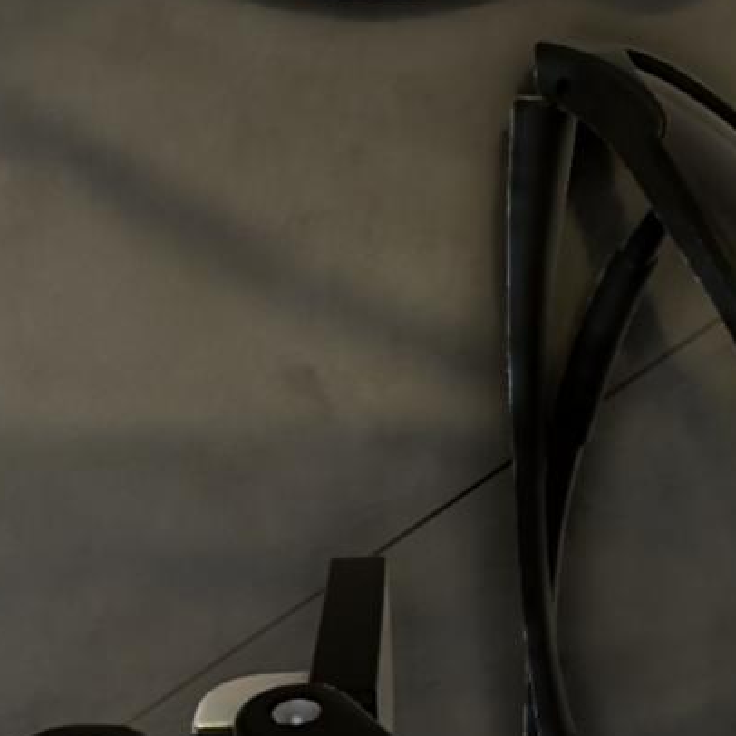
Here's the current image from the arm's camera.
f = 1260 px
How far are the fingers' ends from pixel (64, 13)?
0.10 m
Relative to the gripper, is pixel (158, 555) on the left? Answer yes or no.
yes
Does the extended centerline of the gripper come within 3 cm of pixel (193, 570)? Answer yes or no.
no
